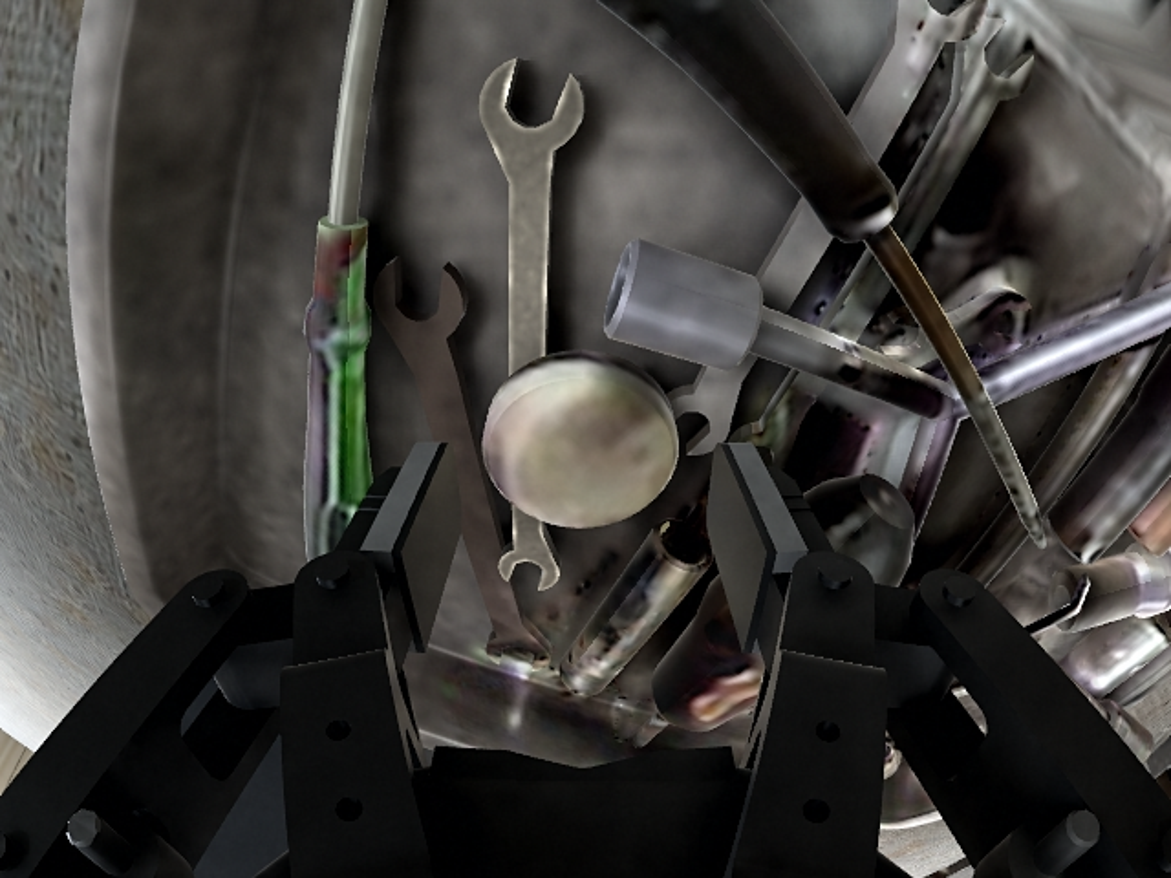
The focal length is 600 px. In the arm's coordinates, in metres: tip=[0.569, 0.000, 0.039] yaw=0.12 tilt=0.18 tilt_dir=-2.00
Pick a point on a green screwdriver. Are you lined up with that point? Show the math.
Green screwdriver: at (330, 346)
Going straight down, the gripper lands at: (586, 475)
Offset right in the image ≈ -0.052 m
Offset up in the image ≈ 0.026 m
Image right, in the arm's axes = (cos(yaw), sin(yaw)) = (cos(0.12), sin(0.12)) = (0.993, 0.120)
Image up, in the arm's axes = (-sin(yaw), cos(yaw)) = (-0.120, 0.993)
Move = offset right × image right + offset up × image up = -0.052 × (0.993, 0.120) + 0.026 × (-0.120, 0.993) = (-0.055, 0.020) m
Target = tip + move = (0.569, 0.000) + (-0.055, 0.020) = (0.514, 0.020) m
Length of the move = √((-0.055)² + 0.020²) = 0.059 m
Lined up (within 0.02 m)? 0.059 ≥ 0.02, so no
